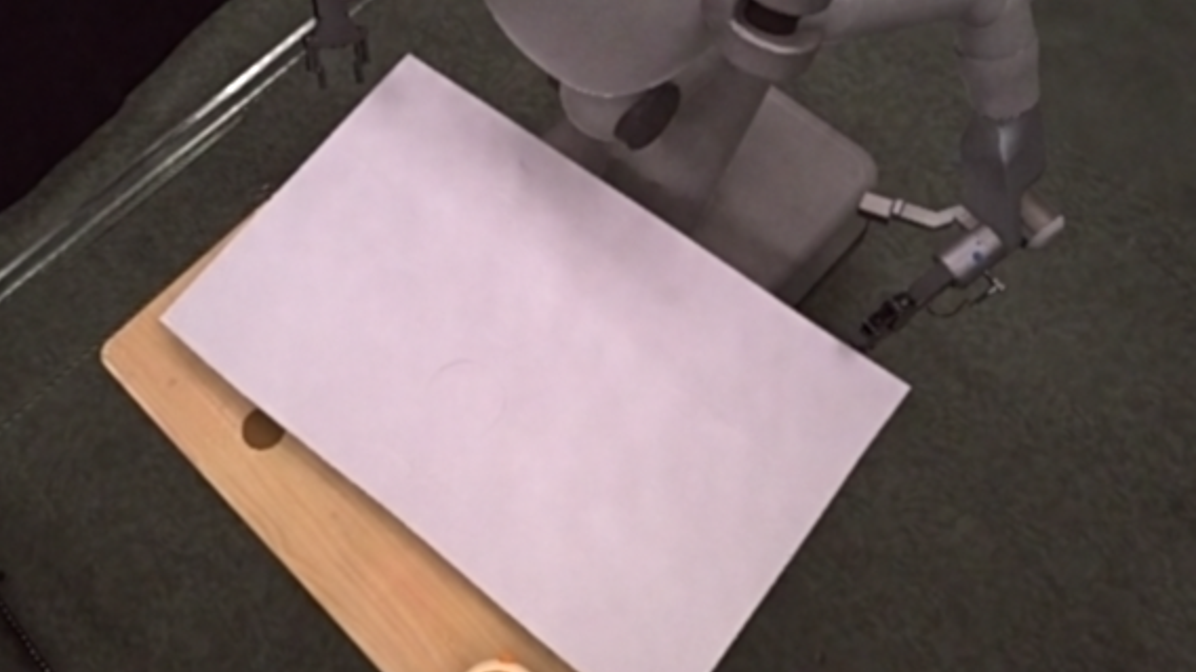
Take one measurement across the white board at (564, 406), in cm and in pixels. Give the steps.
True size ~ 79.0 cm
Endpoints: (270, 200), (787, 562)
Size in pixels = sqrt((787 - 270)**2 + (562 - 200)**2) = 631 px
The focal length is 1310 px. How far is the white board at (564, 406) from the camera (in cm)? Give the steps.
Distance = focal length * true size / size in pixels = 1310 * 79.0 / 631 = 164.0 cm
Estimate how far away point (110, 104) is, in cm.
251.5
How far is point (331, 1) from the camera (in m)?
1.796
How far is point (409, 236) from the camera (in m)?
1.698
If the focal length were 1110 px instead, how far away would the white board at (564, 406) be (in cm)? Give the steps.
Distance = focal length * true size / size in pixels = 1110 * 79.0 / 631 = 139.0 cm
